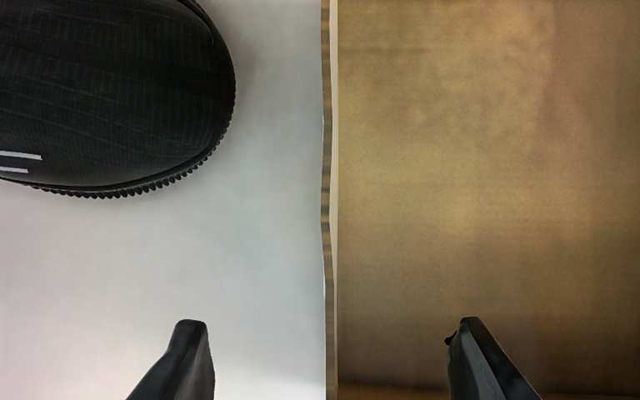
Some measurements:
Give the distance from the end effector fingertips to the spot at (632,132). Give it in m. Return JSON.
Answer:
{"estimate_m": 0.177}
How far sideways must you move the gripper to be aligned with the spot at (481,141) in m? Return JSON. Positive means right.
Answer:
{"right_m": 0.066}
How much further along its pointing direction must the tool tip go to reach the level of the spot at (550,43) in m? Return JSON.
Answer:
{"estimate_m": 0.141}
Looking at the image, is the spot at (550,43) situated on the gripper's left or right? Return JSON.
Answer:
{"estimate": "right"}
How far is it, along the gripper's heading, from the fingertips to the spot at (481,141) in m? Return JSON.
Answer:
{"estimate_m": 0.119}
